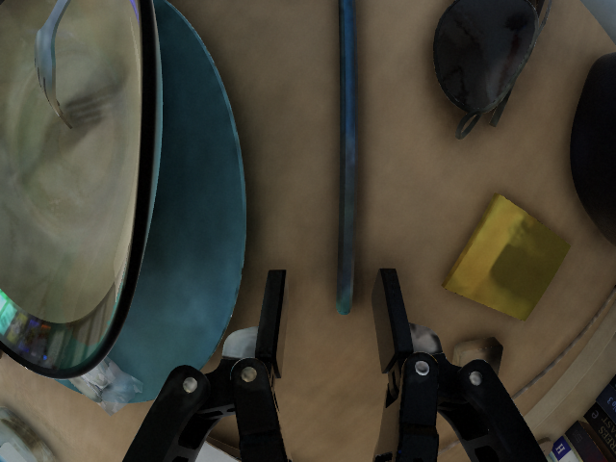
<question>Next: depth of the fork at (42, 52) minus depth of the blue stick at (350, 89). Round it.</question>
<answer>roughly -5 cm</answer>
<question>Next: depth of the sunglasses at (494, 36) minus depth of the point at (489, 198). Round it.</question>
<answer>roughly -4 cm</answer>
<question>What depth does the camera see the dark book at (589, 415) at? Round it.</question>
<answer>roughly 14 cm</answer>
